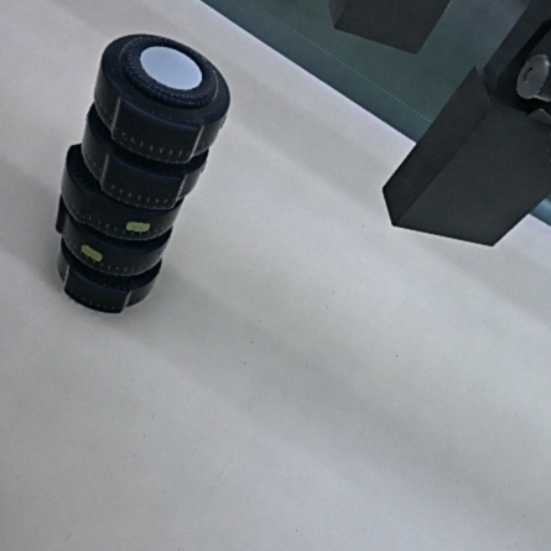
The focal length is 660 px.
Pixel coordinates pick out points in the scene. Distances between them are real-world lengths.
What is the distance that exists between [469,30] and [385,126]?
0.573 ft

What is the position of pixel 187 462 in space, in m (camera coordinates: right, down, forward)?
(-0.023, 0.050, 0.168)

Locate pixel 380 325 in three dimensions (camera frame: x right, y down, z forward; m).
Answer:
(0.036, 0.018, 0.230)

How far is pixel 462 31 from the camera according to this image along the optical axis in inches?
17.15

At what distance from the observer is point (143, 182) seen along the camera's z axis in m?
0.15

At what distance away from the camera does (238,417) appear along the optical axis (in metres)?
0.18

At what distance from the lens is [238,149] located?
259 mm

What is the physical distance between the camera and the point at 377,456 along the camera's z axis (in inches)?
7.65

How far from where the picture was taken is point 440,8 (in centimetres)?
12.4

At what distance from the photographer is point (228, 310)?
0.21 metres

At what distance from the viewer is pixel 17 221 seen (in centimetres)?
19.5

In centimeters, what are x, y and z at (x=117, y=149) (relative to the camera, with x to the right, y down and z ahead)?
(-3.6, -2.7, 15.0)

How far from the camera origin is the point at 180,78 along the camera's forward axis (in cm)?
14.7
